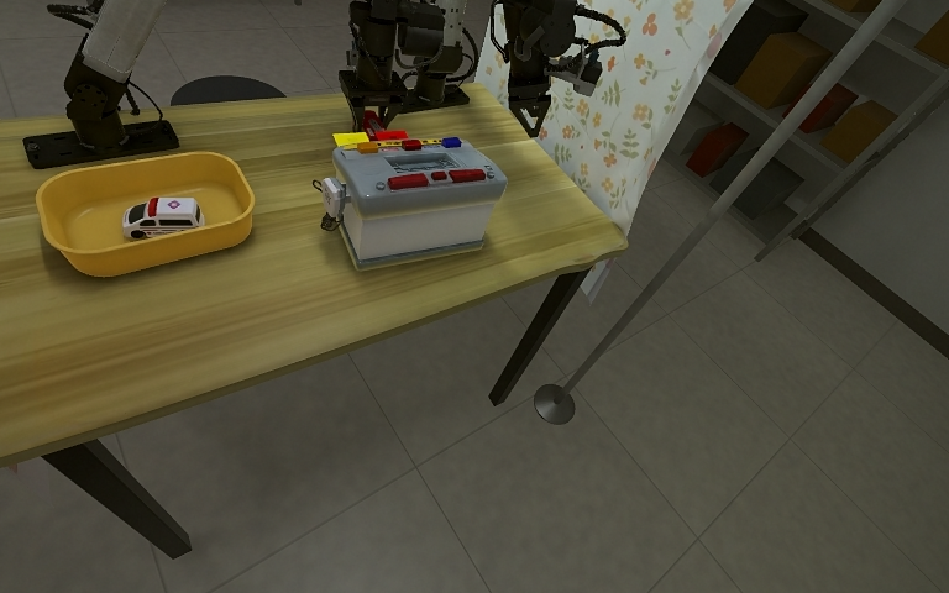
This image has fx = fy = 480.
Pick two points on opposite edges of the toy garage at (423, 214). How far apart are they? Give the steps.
True span ≈ 18.9 cm
Endpoints: (417, 138), (428, 259)
Apparent span = sqrt((428 - 417)^2 + (259 - 138)^2) = 121 px
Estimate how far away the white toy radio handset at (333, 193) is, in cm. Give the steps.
True span ≈ 5.4 cm
Endpoints: (333, 177), (333, 217)
Apparent span = 217 - 177 = 40 px
Depth = focal length * true span / apparent span = 480 * 5.4 / 40 = 64.8 cm
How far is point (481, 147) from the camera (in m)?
1.028
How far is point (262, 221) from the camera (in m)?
0.754
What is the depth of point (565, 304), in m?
1.099
